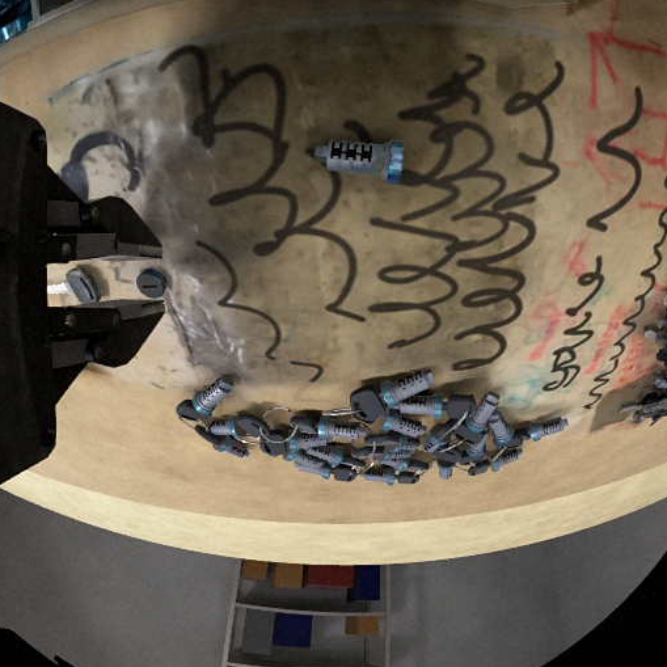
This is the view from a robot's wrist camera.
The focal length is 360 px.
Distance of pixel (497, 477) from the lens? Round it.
About 14 inches from the camera.
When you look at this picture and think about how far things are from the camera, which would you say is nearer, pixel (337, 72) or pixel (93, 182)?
It's pixel (337, 72).
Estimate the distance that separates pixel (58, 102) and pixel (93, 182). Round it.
Roughly 2 inches.
